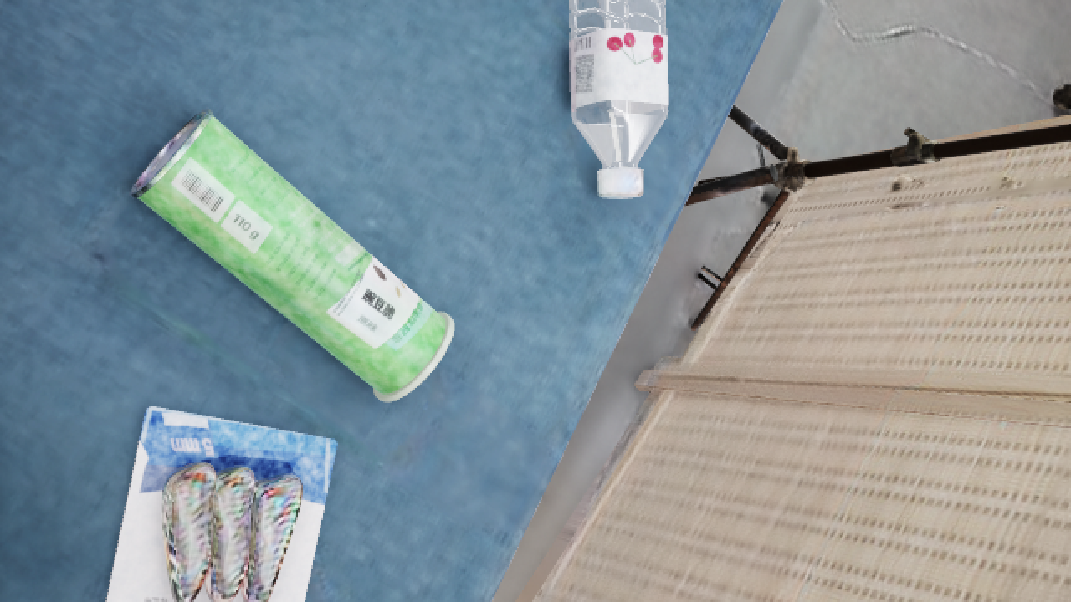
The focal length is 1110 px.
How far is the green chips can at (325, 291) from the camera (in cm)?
65.8
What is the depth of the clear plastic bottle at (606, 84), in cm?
82.1
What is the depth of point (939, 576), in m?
1.173
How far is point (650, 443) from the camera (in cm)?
168.6
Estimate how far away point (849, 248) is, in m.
1.704
